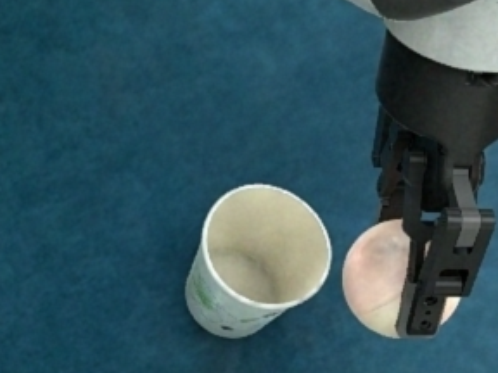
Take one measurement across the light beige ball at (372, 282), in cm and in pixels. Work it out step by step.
Physical span ≈ 5.3 cm
Edges: (368, 326), (380, 222)
Span in the image = √((380 - 368)² + (326 - 222)²) = 105 px
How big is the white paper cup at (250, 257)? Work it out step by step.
Physical span ≈ 7.1 cm
Edges: (216, 202), (283, 310)
Span in the image = √((283 - 216)² + (310 - 202)²) = 127 px
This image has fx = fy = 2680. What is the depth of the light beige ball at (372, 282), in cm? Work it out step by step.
Depth = focal length · physical span / span in the image = 2680 · 5.3 / 105 = 135.3 cm
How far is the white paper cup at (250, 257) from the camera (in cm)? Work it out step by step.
Depth = focal length · physical span / span in the image = 2680 · 7.1 / 127 = 149.8 cm
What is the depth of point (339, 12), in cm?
163.6
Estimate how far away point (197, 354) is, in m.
1.52
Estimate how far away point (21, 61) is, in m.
1.55
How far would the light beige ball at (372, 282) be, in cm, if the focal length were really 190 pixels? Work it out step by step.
Depth = focal length · physical span / span in the image = 190 · 5.3 / 105 = 9.6 cm
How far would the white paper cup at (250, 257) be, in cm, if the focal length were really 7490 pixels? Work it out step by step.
Depth = focal length · physical span / span in the image = 7490 · 7.1 / 127 = 418.7 cm
